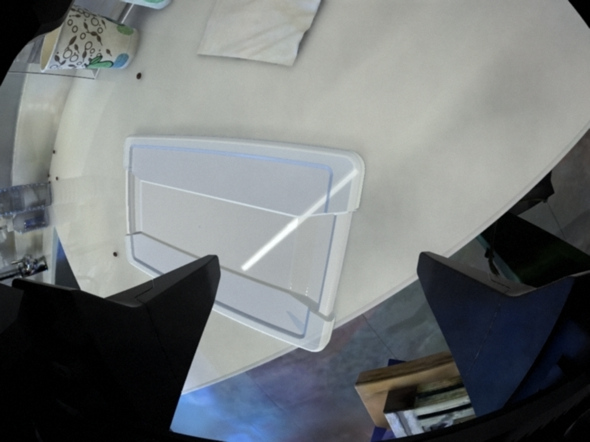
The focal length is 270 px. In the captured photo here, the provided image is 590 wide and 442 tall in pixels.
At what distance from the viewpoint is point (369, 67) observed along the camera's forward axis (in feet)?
0.528

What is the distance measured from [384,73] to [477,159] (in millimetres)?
84

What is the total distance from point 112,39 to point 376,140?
313mm

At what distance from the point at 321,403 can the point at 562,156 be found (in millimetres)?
1659

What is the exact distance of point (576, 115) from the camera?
4.02 inches

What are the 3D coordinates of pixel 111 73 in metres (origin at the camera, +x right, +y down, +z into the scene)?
(-0.263, -0.212, 0.284)

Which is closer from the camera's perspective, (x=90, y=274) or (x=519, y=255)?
(x=519, y=255)

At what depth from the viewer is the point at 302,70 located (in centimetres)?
18.1

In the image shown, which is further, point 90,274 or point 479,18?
point 90,274

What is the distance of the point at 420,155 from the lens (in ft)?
0.526

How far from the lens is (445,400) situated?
0.212m

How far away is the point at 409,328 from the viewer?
3.428ft

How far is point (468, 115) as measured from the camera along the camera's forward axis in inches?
5.54

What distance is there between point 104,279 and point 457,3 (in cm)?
57.8

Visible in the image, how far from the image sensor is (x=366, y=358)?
3.806 ft

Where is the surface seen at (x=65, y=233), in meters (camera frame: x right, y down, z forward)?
(-0.516, 0.029, 0.454)

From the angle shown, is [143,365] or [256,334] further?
[256,334]
